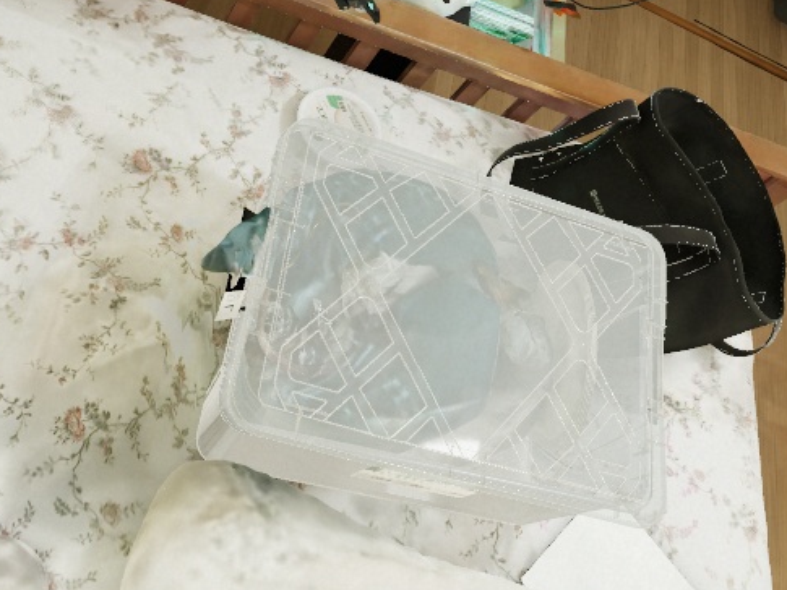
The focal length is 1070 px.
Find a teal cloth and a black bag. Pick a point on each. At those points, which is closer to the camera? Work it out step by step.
Teal cloth: pixel (229, 260), depth ~ 112.3 cm
Black bag: pixel (721, 263), depth ~ 149.8 cm
Depths: 112.3 < 149.8
Closer: teal cloth
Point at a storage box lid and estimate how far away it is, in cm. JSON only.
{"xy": [484, 294], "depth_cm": 128.6}
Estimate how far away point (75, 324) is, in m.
1.29
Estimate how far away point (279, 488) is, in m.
1.24
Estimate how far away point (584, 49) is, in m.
3.20
